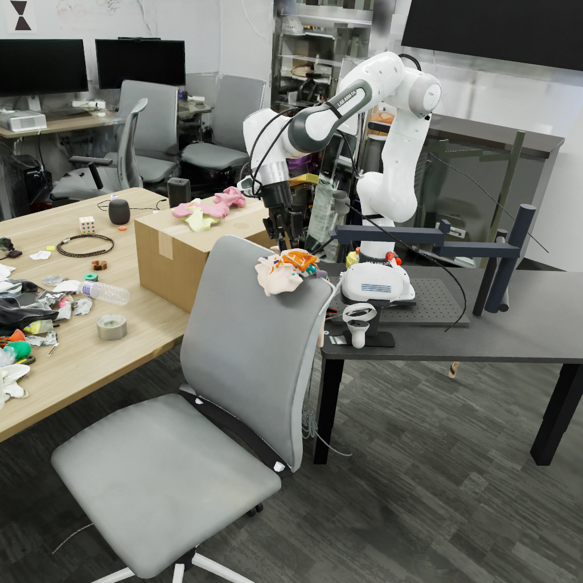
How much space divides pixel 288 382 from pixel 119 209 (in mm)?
1385

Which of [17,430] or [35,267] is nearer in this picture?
[17,430]

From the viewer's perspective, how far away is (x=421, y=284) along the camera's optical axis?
1944 millimetres

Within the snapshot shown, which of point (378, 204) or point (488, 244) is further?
point (378, 204)

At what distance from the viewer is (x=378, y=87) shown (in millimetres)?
1352

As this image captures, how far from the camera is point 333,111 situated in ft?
4.08

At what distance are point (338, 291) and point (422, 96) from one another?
617mm

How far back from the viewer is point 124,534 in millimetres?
1224

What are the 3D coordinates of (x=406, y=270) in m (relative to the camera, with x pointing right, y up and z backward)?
(0.450, 0.082, -2.073)

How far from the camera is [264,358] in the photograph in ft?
4.56

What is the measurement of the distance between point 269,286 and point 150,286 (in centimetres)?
73.5

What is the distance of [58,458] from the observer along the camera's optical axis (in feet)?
4.62

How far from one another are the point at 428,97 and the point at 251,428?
3.517ft

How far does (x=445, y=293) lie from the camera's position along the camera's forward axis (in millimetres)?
1899

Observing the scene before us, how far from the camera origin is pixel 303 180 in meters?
1.31

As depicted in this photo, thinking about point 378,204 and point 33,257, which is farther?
point 33,257

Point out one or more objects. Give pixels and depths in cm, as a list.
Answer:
- controller [357,325]: 154.1 cm
- grey chair [128,489]: 132.8 cm

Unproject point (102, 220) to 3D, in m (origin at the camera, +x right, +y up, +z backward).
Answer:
(-0.862, 0.323, -2.403)
